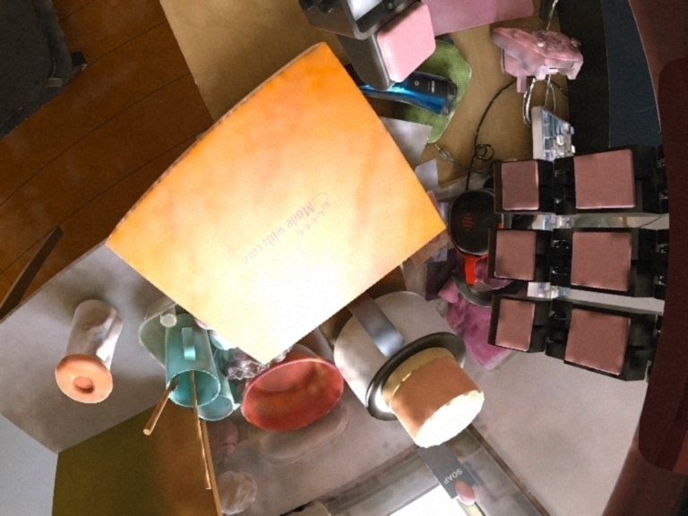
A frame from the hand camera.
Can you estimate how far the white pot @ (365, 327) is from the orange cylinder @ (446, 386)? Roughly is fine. 12cm
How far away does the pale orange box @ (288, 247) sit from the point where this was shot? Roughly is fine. 38cm
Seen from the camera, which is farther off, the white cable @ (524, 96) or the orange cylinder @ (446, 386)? the white cable
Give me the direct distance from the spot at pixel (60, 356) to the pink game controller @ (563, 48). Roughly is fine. 93cm
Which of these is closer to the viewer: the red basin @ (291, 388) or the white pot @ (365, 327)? the white pot
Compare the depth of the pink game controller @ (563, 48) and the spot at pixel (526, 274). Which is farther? the pink game controller @ (563, 48)
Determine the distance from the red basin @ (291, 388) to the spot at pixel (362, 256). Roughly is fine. 39cm
